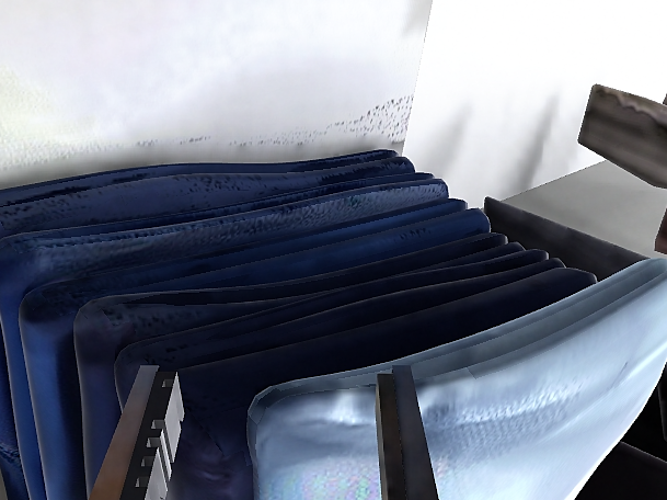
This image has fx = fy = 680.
distance camera to the spot at pixel (620, 327): 241 mm
distance from camera to the spot at pixel (151, 485): 113 mm
camera range to the spot at pixel (93, 306): 224 mm
depth reading for the spot at pixel (377, 302): 262 mm
camera-to-spot at pixel (152, 200) distance: 284 mm
the spot at pixel (10, 407) z-depth: 298 mm
the spot at pixel (233, 381) camera range: 206 mm
